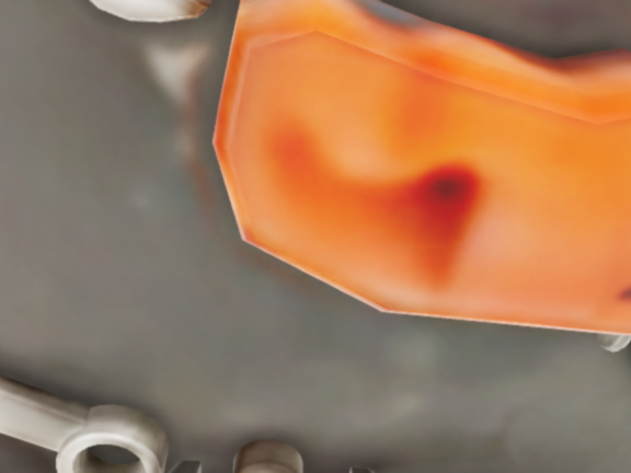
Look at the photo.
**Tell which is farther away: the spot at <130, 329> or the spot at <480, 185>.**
That would be the spot at <130, 329>.

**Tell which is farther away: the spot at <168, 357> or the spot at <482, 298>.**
That would be the spot at <168, 357>.

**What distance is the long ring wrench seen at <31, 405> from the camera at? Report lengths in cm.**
The camera is 11.6 cm from the long ring wrench seen at <31, 405>.

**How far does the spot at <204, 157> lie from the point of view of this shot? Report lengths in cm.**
10.1 cm.

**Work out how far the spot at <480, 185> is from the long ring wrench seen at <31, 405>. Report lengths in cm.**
My estimate is 7.6 cm.

